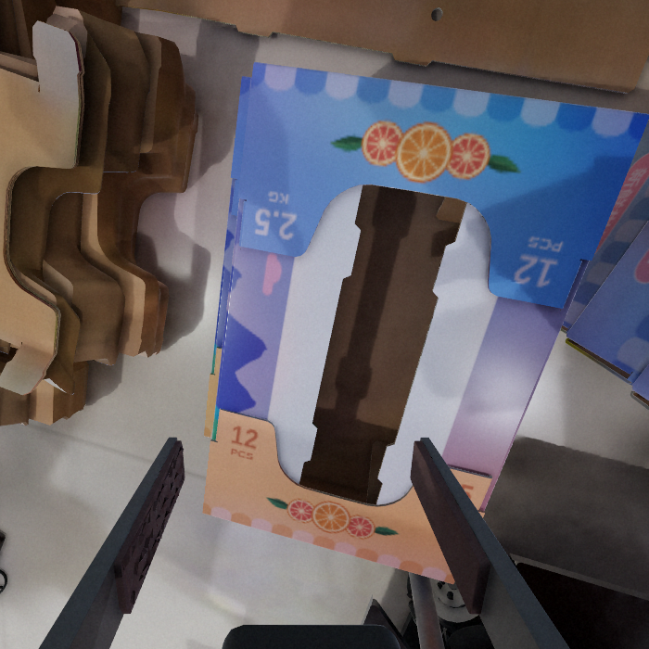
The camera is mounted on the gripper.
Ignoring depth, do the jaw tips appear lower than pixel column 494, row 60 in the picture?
Yes.
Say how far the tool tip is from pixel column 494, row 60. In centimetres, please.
~43.5 cm.
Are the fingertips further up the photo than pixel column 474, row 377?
No.
